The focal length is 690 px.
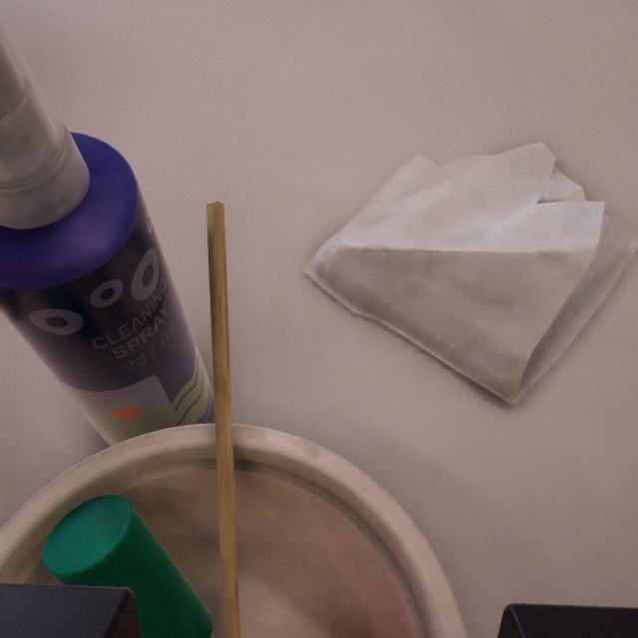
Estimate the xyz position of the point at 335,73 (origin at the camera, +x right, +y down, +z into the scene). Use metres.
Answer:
(0.010, -0.144, 0.405)

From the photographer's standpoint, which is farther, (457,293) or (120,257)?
(457,293)

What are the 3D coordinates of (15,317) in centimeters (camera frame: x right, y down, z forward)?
(-8.3, 0.0, 18.9)

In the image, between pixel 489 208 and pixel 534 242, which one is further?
pixel 489 208

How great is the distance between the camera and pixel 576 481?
0.281m

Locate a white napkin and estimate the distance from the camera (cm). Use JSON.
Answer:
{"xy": [419, 245], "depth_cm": 31.0}

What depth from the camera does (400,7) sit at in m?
0.435

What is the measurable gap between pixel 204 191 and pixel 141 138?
5.4 cm

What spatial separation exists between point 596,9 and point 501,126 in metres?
0.124

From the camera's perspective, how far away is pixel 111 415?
0.800 ft

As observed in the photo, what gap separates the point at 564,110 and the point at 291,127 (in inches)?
6.03

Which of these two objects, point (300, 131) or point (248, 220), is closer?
point (248, 220)

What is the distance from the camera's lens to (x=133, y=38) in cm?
42.2

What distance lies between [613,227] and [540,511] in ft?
0.495

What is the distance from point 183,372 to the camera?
0.817 ft

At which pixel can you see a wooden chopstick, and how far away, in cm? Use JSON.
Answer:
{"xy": [231, 592], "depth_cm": 21.3}

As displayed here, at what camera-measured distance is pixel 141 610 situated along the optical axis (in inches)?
8.29

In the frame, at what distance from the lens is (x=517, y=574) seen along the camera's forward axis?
0.864ft

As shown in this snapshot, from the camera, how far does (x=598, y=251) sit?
1.103ft
